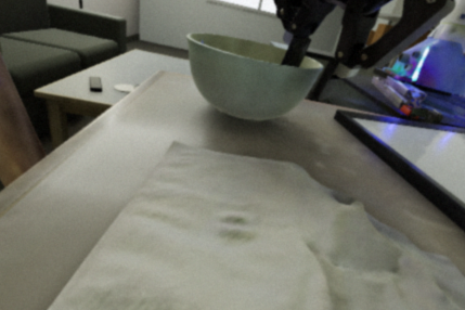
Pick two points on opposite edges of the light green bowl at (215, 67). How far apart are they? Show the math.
Real span: about 12.1 cm
Edge pixels: (190, 68), (307, 94)
Span in pixels = sqrt((307 - 190)^2 + (94 - 68)^2) = 120 px
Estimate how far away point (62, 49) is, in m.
1.534
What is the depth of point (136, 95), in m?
0.286
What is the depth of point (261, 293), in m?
0.106
